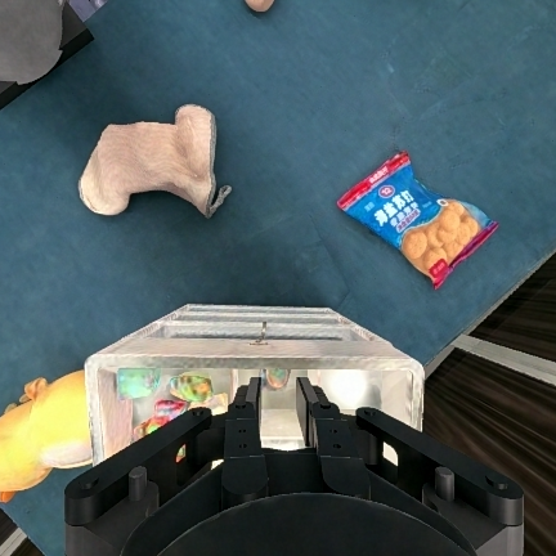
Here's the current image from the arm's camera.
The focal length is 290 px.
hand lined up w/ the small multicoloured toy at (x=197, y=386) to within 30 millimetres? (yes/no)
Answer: no
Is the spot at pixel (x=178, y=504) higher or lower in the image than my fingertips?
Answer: The spot at pixel (x=178, y=504) is lower in the image.
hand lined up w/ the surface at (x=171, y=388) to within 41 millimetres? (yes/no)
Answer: no
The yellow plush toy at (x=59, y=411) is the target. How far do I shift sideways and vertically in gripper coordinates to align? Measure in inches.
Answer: Move the gripper 9.7 inches to the left and 3.4 inches down.
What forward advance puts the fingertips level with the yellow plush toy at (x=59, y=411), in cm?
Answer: Looks like 16.5 centimetres.
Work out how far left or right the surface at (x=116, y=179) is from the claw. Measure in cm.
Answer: 20.2 centimetres to the left, roughly.
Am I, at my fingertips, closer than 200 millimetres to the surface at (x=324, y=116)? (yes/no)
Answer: no
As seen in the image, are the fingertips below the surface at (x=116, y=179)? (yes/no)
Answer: Yes.
